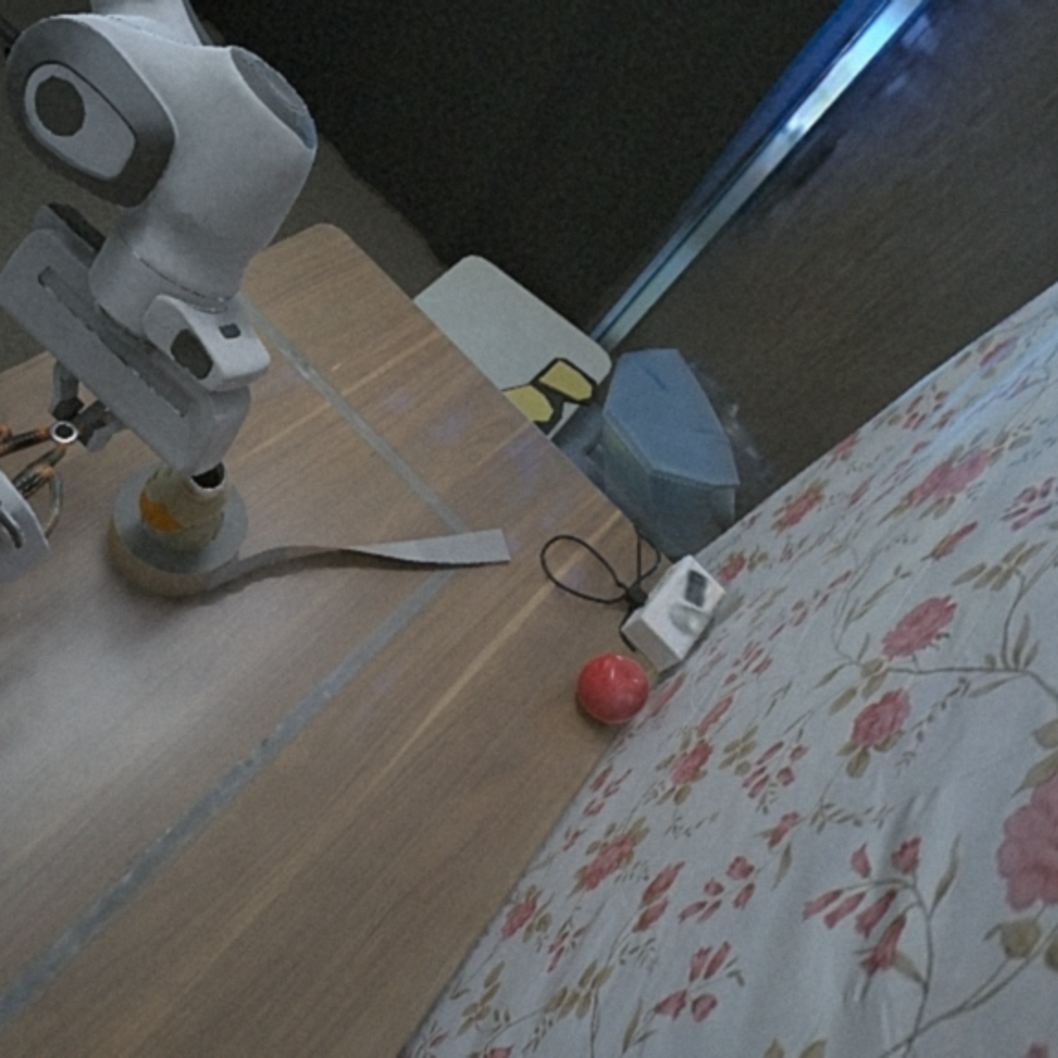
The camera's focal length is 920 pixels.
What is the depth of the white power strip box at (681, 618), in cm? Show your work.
Real size ≈ 7.8 cm
Endpoints: (649, 593), (700, 633)
Size in the image = √((700 - 649)² + (633 - 593)²) = 65 px
Distance from the camera = focal length × real size / size in the image = 920 × 7.8 / 65 = 110.4 cm
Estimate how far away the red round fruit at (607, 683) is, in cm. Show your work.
Real size ≈ 7.5 cm
Endpoints: (587, 663), (637, 712)
Size in the image = √((637 - 587)² + (712 - 663)²) = 70 px
Distance from the camera = focal length × real size / size in the image = 920 × 7.5 / 70 = 98.6 cm
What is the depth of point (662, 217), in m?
2.185
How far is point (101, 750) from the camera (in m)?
0.811
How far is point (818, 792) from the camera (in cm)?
59.0
